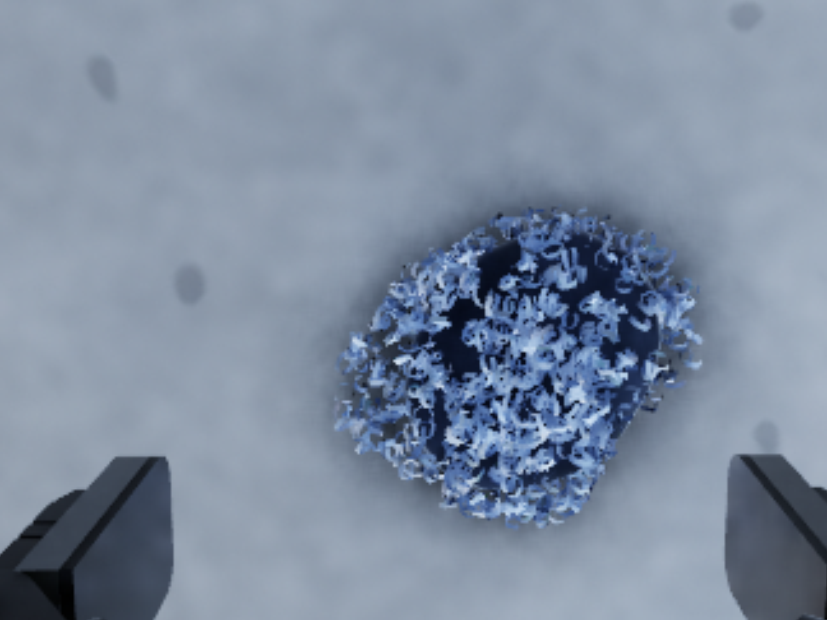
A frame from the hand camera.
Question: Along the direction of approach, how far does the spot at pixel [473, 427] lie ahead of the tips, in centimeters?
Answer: 4.5 cm.

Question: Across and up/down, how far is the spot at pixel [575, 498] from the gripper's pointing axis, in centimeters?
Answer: Right by 2.7 cm, down by 2.1 cm.

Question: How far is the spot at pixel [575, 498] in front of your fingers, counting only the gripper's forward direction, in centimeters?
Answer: 4.6 cm.

